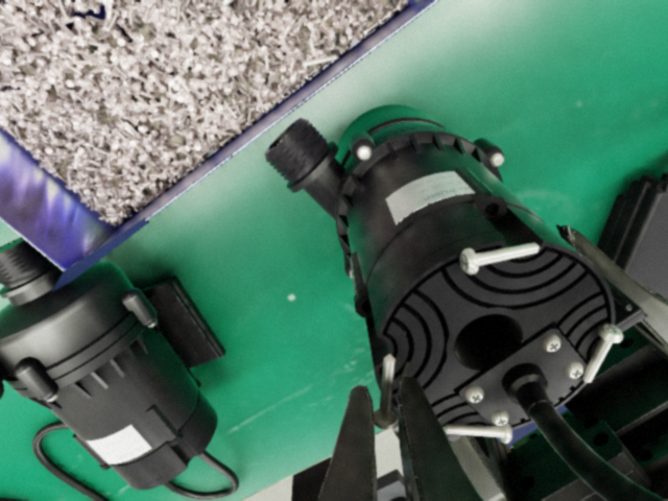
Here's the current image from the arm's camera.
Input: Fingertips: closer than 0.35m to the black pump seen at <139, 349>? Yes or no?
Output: Yes.
